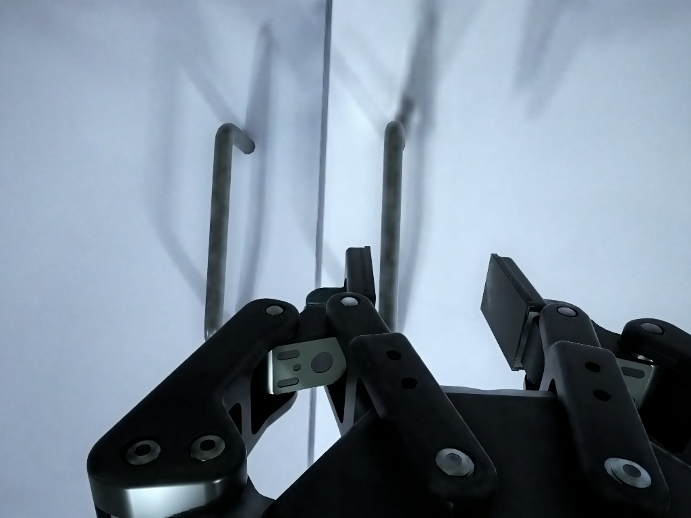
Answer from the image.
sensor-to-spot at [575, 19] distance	22.4 centimetres.
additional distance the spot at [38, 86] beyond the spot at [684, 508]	19.0 centimetres.
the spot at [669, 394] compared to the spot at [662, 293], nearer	The spot at [669, 394].
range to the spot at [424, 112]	23.2 centimetres.
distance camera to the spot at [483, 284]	22.2 centimetres.
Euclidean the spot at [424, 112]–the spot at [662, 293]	13.4 centimetres.
